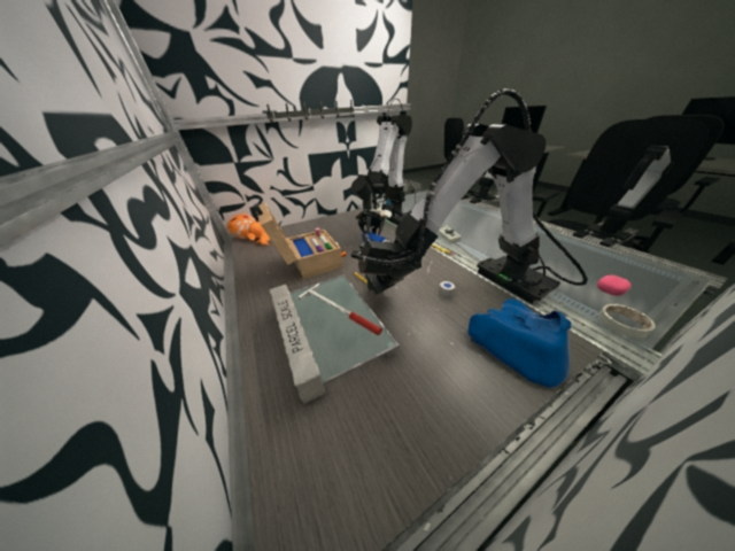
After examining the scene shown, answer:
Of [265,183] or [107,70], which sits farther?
[265,183]

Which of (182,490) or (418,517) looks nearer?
(182,490)

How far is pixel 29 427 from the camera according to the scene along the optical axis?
0.15 metres

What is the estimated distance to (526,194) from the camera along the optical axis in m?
0.48

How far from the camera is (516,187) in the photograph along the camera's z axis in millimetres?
458

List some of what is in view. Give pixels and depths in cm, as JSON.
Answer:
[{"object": "wooden chest", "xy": [306, 264], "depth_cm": 71.3}, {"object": "scale", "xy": [323, 333], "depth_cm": 50.5}, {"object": "orange plush toy", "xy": [247, 224], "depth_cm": 96.0}, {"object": "tape roll", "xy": [614, 325], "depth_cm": 51.6}]

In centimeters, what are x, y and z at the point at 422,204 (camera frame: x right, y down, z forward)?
(11.4, -14.7, 46.3)

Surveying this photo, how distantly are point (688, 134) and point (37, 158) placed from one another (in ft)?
7.87

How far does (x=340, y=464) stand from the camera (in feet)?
1.13

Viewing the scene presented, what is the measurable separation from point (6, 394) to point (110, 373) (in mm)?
84

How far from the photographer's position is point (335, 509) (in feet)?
1.00

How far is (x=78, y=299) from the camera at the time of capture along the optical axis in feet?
0.71

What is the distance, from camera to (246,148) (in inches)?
36.90

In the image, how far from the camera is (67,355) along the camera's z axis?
0.19m

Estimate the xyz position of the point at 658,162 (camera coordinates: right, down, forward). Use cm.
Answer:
(98.6, -38.3, 75.1)

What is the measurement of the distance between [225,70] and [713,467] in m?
1.26

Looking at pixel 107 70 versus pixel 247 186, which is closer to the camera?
pixel 107 70

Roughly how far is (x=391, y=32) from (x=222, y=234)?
46.38 inches
